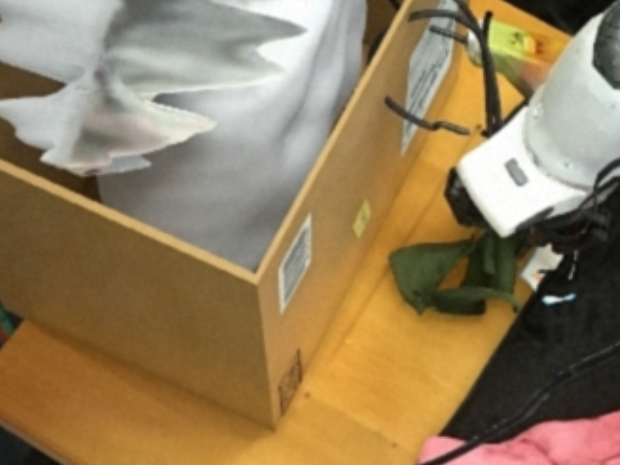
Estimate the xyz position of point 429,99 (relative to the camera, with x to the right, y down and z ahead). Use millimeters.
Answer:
(102, -113, 1267)

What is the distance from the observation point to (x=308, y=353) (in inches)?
48.35

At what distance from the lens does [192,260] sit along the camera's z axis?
0.972m

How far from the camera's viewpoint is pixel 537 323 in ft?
4.150

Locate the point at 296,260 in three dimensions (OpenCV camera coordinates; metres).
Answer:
(-0.009, 0.020, 1.031)

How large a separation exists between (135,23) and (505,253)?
413 mm

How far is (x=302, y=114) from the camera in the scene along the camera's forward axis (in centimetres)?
110.6

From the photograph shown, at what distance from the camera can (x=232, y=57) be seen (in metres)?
0.989

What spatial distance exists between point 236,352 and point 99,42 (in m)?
0.249

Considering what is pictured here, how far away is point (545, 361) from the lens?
1252mm

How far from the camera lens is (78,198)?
984 millimetres

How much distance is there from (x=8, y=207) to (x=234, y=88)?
0.588 ft

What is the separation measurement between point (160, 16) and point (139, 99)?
0.186ft

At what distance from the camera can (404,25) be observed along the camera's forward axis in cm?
105.7

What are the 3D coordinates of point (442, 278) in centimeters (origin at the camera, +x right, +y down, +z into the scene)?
(11.3, 3.9, 126.1)

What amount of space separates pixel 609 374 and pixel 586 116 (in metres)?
0.350

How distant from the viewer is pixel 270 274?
0.976 meters
